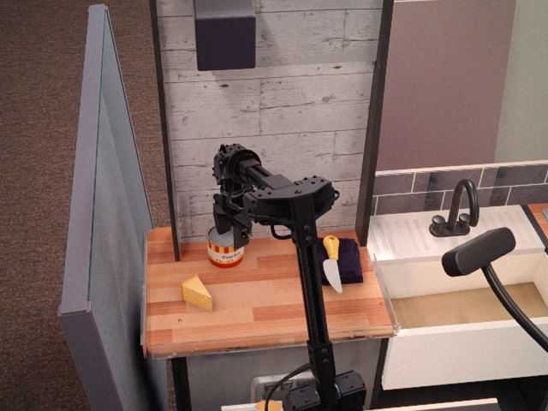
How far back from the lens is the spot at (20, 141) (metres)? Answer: 2.43m
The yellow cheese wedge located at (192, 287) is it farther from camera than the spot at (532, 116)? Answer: no
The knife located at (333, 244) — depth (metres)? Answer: 1.26m
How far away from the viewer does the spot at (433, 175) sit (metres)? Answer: 1.32m
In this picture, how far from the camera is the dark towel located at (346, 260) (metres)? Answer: 1.25m
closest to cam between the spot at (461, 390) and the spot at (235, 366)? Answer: the spot at (235, 366)
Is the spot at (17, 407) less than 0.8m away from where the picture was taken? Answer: no
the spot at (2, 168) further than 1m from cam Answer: yes
